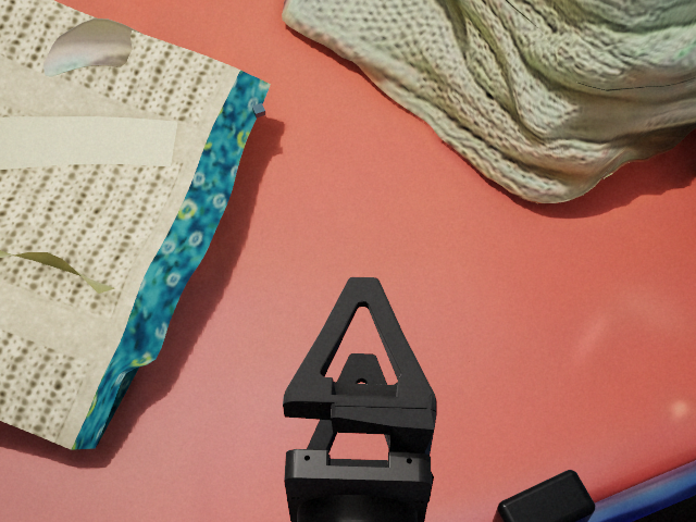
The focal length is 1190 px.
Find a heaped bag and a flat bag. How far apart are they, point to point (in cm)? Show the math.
Heaped bag: at (510, 110), depth ~ 102.2 cm
Flat bag: at (110, 48), depth ~ 102.8 cm
Difference across the image ~ 34.9 cm
Depth difference = 102.8 - 102.2 = 0.6 cm
Total distance = sqrt(difference across the image**2 + depth difference**2) = sqrt(34.9**2 + 0.6**2) = 34.9 cm
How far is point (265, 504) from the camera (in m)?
0.915
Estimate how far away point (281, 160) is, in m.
1.071
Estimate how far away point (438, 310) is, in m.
0.997
